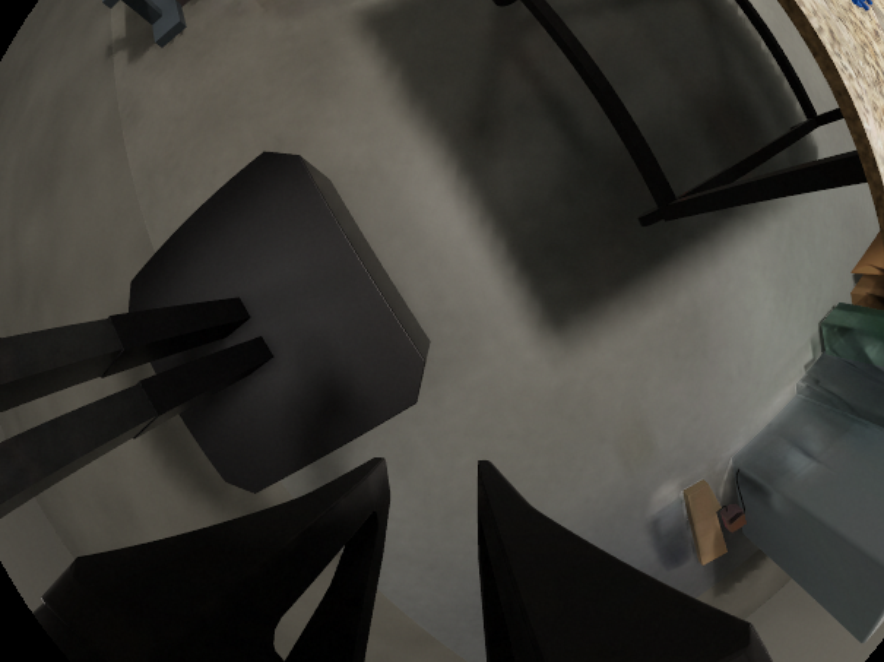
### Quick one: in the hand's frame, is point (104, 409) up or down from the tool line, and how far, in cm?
Down 9.5 cm

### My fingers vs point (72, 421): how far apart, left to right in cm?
Left 37.8 cm

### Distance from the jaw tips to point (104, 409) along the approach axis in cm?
About 13.6 cm

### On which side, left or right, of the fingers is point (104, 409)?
Left

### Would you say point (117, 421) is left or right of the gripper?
Left

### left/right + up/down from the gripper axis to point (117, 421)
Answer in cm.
Left 37.0 cm; down 11.1 cm

